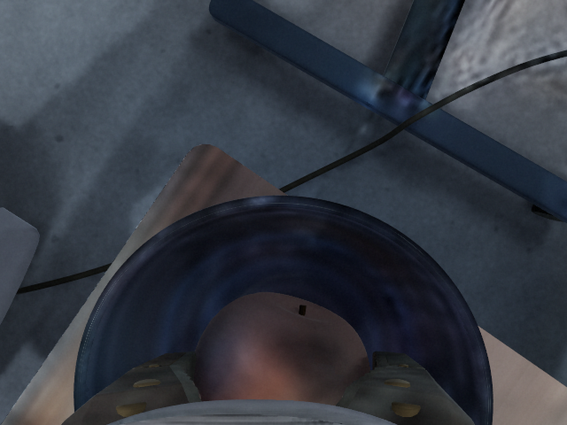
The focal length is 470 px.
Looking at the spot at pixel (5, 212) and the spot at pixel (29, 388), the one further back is the spot at pixel (5, 212).
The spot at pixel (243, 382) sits 16.0 centimetres from the camera.
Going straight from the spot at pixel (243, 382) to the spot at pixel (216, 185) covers 10.8 centimetres.
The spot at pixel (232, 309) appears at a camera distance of 18.2 centimetres.
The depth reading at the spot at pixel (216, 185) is 23.8 centimetres.
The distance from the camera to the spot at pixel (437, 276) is 15.9 centimetres.
